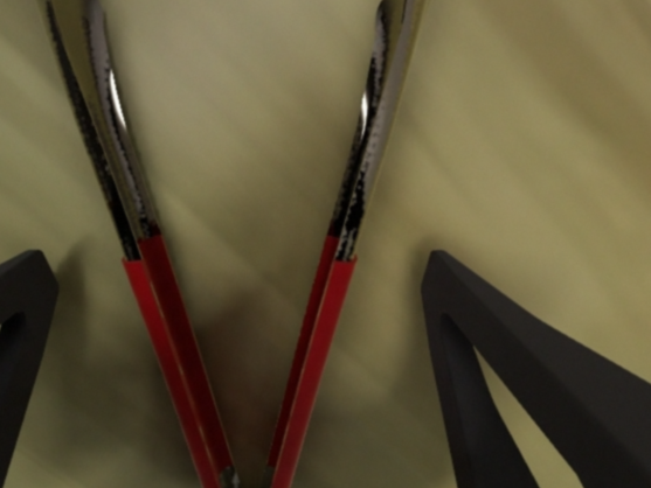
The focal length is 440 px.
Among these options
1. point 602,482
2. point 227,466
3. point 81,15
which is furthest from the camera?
point 227,466

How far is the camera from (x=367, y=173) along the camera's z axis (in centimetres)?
10.0

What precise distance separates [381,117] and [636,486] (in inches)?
2.85

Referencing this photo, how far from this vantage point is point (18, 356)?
92 mm

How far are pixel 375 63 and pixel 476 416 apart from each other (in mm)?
84

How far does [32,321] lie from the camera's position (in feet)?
0.316

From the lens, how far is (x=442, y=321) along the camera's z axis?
0.338ft

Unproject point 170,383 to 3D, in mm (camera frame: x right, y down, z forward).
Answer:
(-41, 37, 115)

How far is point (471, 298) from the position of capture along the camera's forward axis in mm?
87

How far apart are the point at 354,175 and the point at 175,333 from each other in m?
0.068

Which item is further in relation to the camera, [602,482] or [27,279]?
[27,279]

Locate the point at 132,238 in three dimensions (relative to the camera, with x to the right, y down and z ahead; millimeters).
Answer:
(-45, -1, 100)

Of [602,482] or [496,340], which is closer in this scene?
[602,482]

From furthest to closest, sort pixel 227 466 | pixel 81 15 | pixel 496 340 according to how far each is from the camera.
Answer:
pixel 227 466
pixel 81 15
pixel 496 340

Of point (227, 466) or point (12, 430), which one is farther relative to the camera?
point (227, 466)

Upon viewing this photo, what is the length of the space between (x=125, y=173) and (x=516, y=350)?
9.7 cm

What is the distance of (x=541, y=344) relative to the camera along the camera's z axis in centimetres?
7.1

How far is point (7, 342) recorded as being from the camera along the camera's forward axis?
92 millimetres

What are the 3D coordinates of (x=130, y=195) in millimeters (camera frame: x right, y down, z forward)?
(-51, -13, 112)

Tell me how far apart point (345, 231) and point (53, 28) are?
0.073 m

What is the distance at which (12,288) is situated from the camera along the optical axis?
0.089m

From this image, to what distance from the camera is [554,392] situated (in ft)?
0.209

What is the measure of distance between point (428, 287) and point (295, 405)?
1.88 inches
